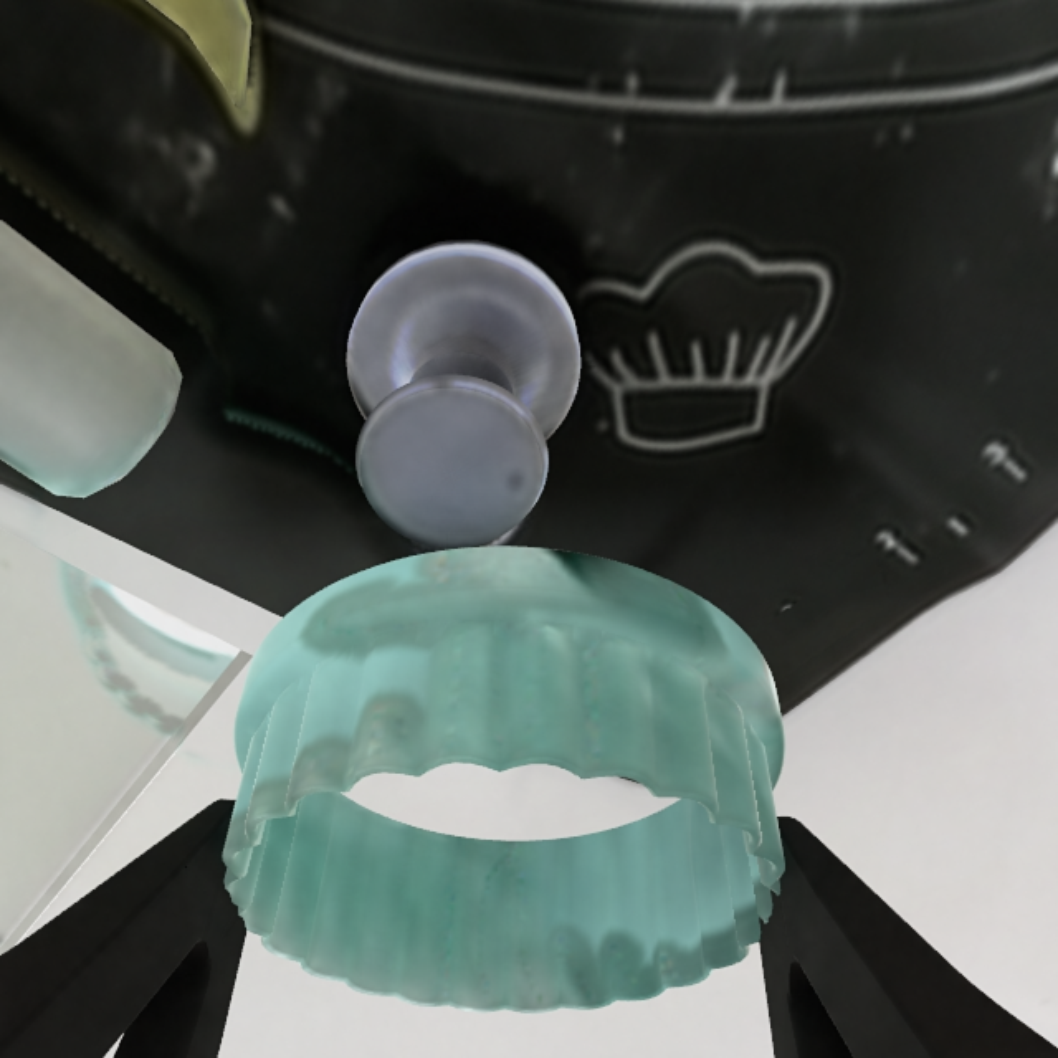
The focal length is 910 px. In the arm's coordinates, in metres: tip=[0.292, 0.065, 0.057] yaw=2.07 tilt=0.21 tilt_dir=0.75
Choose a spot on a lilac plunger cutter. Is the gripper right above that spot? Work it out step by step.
Lilac plunger cutter: at (457, 410)
Where the gripper would land: (504, 484)
Error right in the picture ≈ -0.005 m
Error up in the picture ≈ 0.040 m
Picture right, in the arm's axes = (cos(yaw), sin(yaw)) = (cos(2.07), sin(2.07)) = (-0.479, 0.878)
Picture up, in the arm's axes = (-sin(yaw), cos(yaw)) = (-0.878, -0.479)
Move = error right × picture right + error up × picture up = -0.005 × (-0.479, 0.878) + 0.040 × (-0.878, -0.479) = (-0.033, -0.024) m
Target = tip + move = (0.292, 0.065) + (-0.033, -0.024) = (0.259, 0.041) m
Length of the move = √((-0.033)² + (-0.024)²) = 0.041 m
Lined up (within 0.02 m)? 0.041 ≥ 0.02, so no
